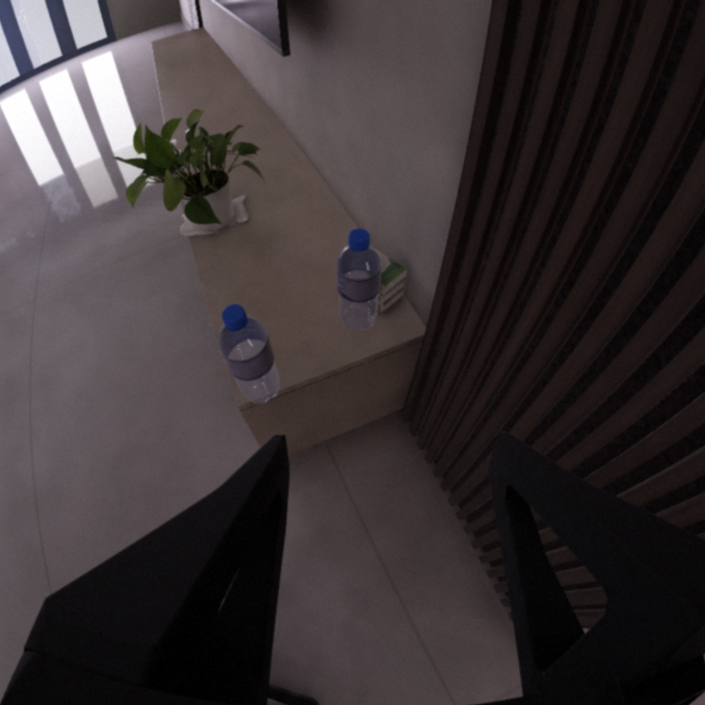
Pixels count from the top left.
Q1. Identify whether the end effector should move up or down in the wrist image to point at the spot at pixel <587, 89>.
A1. Up

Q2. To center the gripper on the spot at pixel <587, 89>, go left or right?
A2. Right

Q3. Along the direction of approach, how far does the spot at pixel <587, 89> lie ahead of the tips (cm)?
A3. 20.7 cm

